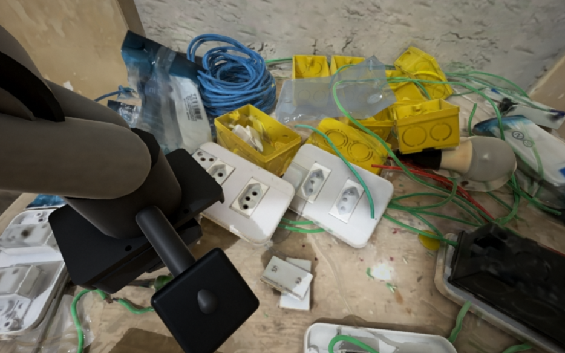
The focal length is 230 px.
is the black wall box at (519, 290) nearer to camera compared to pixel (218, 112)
yes

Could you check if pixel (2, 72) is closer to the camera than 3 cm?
no

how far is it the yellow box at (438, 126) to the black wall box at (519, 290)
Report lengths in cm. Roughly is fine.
18 cm

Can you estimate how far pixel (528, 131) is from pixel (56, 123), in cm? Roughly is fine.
52 cm

